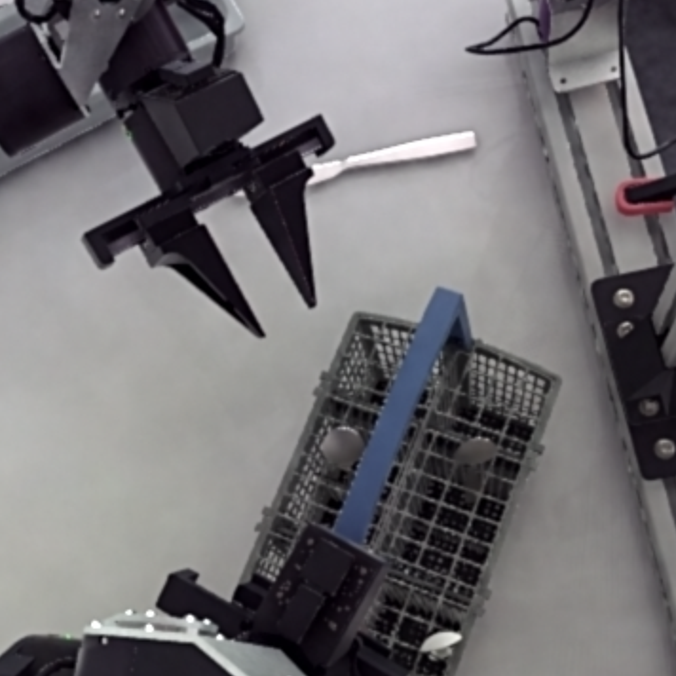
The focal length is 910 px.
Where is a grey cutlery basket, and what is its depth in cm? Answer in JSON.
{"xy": [390, 433], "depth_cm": 49.3}
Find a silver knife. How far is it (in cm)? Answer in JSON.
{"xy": [468, 139], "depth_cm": 77.7}
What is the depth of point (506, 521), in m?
0.574
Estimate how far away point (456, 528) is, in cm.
69.3
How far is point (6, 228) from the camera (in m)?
0.812
